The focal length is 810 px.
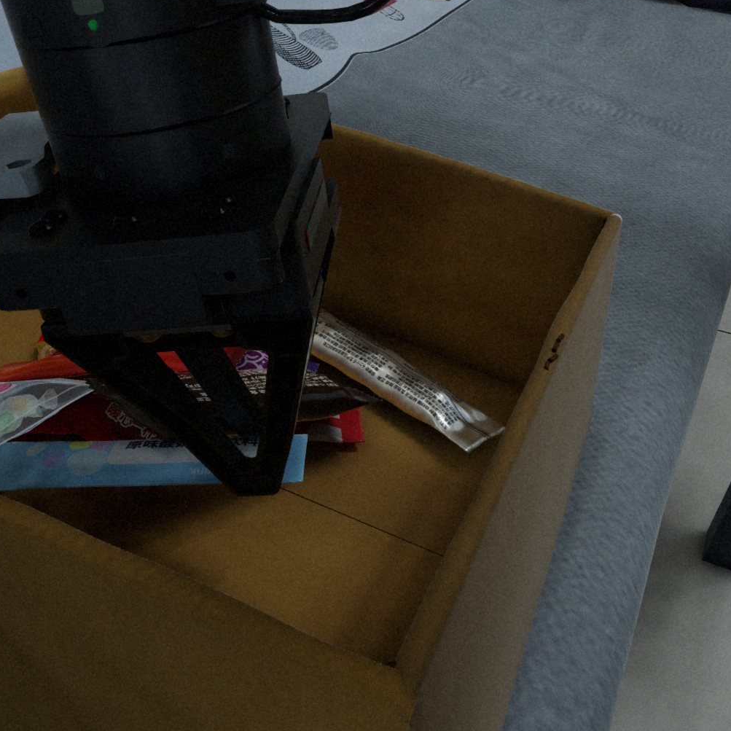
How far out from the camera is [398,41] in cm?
92.3

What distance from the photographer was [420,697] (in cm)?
14.8

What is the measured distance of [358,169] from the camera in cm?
39.4

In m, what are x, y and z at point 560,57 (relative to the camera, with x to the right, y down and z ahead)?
(0.232, -0.366, 0.960)

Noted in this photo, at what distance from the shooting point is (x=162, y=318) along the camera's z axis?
169 millimetres

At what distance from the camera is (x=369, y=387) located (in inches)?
15.00

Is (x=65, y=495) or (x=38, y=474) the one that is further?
(x=65, y=495)

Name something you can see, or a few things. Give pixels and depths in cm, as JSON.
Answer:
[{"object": "silver stick pack", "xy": [431, 404], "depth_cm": 36.6}]

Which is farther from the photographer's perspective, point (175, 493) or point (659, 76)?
point (659, 76)

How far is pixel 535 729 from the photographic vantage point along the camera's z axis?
288 millimetres

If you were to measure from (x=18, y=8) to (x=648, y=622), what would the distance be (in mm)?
719

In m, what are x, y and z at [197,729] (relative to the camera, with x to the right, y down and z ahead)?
(-0.037, 0.081, 0.179)

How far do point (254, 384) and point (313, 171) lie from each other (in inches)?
4.72

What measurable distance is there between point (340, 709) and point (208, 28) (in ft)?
0.450

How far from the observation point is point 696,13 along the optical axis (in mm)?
1186

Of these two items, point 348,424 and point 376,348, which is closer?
point 348,424

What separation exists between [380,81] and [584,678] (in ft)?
2.145

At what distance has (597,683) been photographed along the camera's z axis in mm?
316
